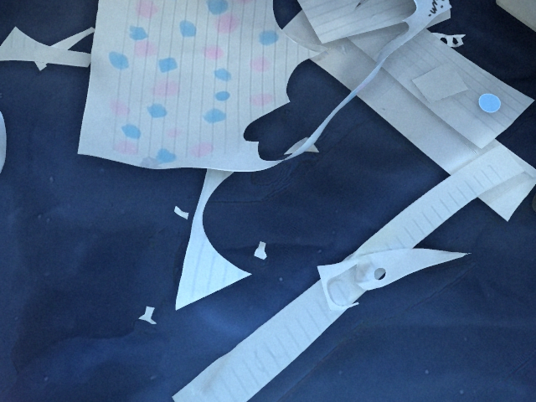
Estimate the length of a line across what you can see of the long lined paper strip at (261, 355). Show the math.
Actual span ≈ 2.6 cm
Edges: (247, 338), (277, 374)
Span in the image = √((277 − 247)² + (374 − 338)²) = 47 px
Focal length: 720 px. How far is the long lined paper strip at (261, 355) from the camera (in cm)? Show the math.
Depth = focal length × actual span ÷ span in the image = 720 × 2.6 ÷ 47 = 39.8 cm
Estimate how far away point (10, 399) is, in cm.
39.3
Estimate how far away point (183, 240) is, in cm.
43.0
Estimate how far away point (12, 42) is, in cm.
46.5
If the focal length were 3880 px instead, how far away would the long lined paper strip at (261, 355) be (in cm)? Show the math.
Depth = focal length × actual span ÷ span in the image = 3880 × 2.6 ÷ 47 = 214.6 cm
